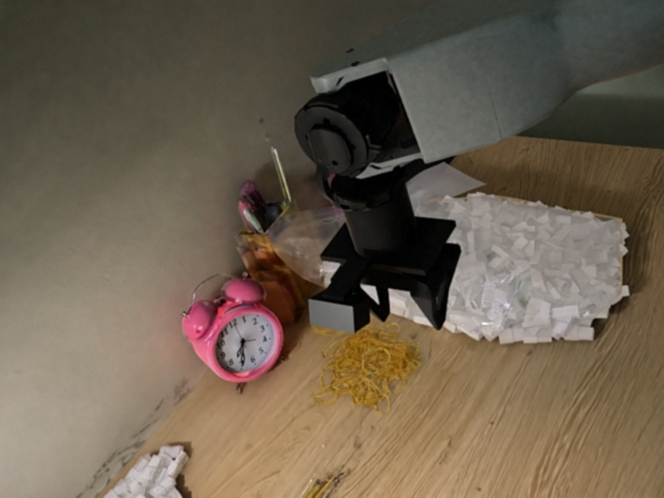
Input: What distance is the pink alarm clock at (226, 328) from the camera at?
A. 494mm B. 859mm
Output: B
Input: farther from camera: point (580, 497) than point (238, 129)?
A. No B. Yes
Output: A
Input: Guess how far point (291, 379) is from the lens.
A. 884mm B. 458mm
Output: A
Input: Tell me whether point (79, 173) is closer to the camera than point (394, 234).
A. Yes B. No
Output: B
